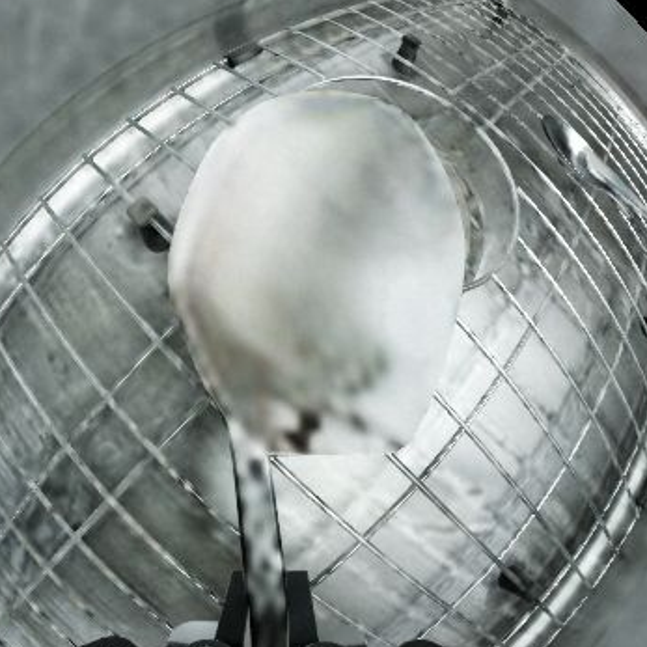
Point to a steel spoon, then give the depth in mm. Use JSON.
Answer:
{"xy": [564, 135], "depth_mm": 149}

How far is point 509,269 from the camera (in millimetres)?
164

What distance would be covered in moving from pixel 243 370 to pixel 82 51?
0.146 metres

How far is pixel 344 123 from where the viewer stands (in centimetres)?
10.1

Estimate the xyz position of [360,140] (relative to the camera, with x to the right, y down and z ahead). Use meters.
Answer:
(0.014, -0.061, 0.102)

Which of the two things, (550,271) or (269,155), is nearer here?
(269,155)

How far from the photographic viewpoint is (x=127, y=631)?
0.293 feet

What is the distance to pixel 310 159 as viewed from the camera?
0.329ft

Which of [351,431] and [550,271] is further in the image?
[550,271]

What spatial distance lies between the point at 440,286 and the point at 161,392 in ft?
0.360

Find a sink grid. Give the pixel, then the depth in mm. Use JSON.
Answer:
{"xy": [155, 234], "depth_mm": 119}

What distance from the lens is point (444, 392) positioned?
14.4 centimetres

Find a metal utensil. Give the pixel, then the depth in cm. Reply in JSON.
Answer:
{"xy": [312, 256], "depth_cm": 9.8}

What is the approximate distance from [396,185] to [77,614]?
0.227 m

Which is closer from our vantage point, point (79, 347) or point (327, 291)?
point (327, 291)

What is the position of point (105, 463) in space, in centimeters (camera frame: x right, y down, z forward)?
(-8.9, 5.7, 11.0)

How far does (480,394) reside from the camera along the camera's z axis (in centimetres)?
14.5

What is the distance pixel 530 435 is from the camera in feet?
0.462

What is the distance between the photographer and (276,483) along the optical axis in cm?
12.3

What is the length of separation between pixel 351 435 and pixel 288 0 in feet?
0.747
